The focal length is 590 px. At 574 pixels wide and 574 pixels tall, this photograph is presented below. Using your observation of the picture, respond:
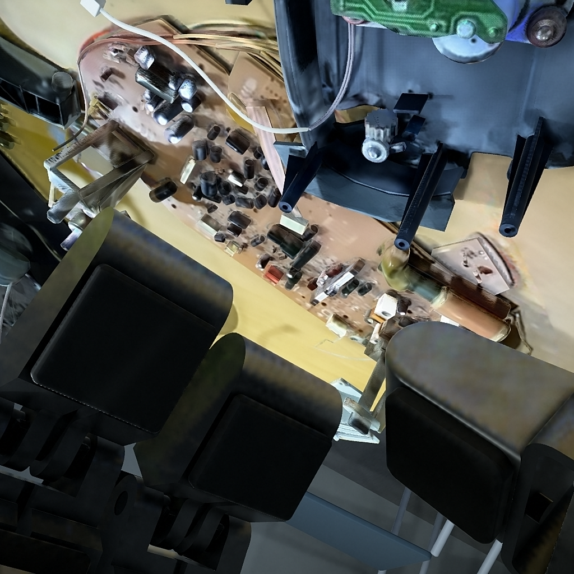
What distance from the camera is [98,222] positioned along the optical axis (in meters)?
0.088

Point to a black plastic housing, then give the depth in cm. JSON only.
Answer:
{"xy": [498, 83], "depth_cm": 21.8}

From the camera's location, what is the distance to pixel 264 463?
94 millimetres

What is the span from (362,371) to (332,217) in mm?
158

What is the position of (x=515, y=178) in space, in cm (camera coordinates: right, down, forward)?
(8.2, -3.9, 21.2)

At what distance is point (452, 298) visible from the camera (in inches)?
12.04

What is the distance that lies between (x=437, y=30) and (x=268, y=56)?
90mm

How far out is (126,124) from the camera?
1.087 feet

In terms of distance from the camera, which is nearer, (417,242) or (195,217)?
(417,242)

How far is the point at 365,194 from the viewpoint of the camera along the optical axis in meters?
0.265

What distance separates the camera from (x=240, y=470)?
0.092m

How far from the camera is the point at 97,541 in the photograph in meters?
0.088

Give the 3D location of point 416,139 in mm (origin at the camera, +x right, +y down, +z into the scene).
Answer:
(56, -64, 254)

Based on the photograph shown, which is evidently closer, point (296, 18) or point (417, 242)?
point (296, 18)

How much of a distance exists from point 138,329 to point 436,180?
18.8cm

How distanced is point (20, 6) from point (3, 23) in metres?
0.022

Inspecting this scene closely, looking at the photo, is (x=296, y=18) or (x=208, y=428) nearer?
(x=208, y=428)

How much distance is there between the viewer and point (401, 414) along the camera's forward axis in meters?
0.090
